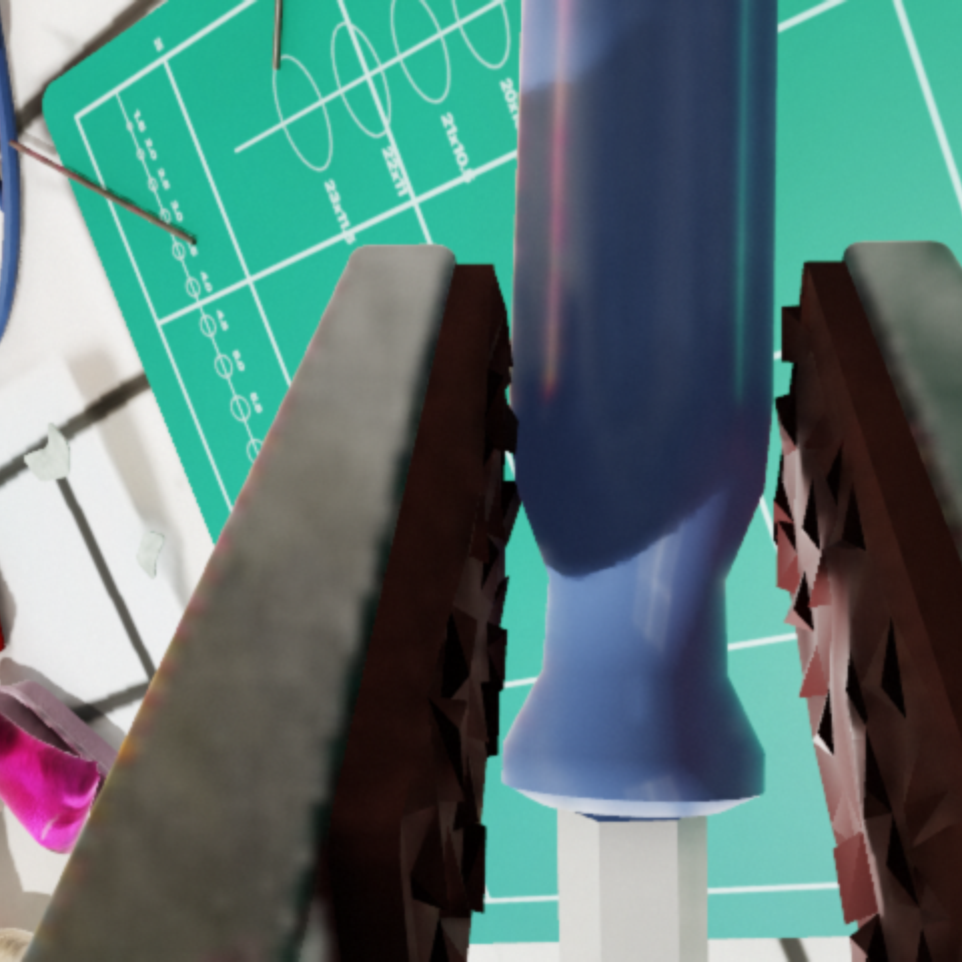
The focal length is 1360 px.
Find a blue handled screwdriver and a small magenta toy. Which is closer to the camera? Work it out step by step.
Blue handled screwdriver: pixel (632, 778), depth ≈ 6.6 cm
Small magenta toy: pixel (17, 774), depth ≈ 36.5 cm
Comparison: 6.6 < 36.5
Closer to the camera: blue handled screwdriver
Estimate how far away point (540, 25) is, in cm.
7.5
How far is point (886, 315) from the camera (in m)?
0.062
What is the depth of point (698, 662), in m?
0.069
